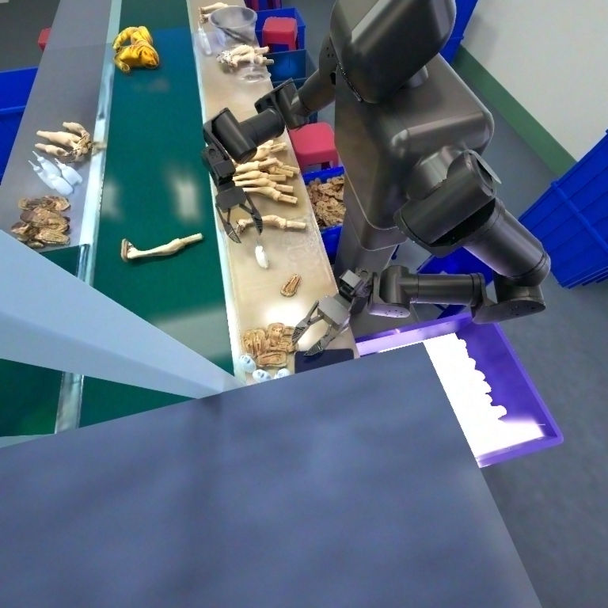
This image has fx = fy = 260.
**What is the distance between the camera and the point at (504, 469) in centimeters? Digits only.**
123.8

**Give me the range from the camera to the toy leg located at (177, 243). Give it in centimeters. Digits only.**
82.3

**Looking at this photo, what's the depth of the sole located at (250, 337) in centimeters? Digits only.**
71.4

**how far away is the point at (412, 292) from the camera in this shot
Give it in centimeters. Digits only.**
64.1

